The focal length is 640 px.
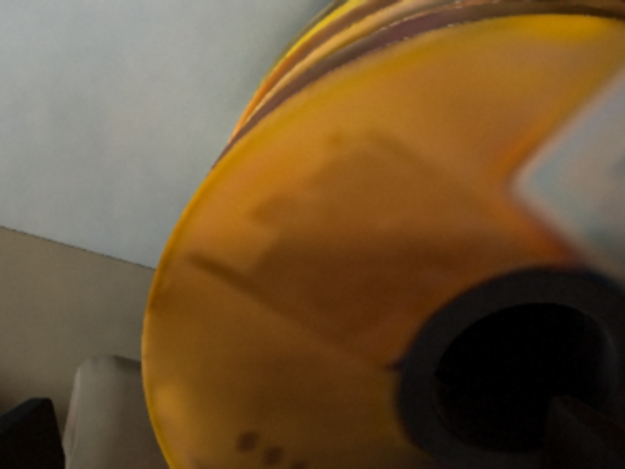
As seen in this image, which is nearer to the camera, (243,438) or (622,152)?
(622,152)

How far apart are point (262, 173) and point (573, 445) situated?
5.7 cm

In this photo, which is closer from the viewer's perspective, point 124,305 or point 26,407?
point 26,407

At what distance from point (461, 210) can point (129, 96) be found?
91 mm

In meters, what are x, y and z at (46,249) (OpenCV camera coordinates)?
(-0.070, 0.004, 0.169)

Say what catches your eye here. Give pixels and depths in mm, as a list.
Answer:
- ribbon spool (316, 39): 130 mm

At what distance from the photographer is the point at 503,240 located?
0.098 metres

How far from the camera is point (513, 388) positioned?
0.131 meters

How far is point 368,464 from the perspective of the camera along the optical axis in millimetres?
117

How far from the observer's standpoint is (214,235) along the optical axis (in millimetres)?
96

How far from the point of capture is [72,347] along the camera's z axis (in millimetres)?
183

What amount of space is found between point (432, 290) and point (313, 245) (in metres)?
0.020

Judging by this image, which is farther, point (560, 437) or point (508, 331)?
point (508, 331)

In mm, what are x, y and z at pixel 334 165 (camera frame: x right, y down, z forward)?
(3, -10, 92)

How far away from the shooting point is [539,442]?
11.7cm

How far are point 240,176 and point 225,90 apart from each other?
0.065m

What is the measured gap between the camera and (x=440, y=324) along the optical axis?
0.340 ft

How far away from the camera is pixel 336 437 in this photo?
0.373 ft
